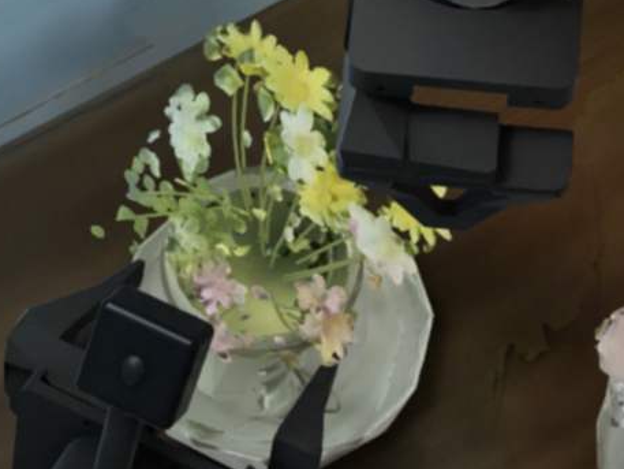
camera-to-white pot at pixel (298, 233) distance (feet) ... 4
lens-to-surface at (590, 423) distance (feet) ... 5
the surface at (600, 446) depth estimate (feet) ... 5
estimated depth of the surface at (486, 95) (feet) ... 5
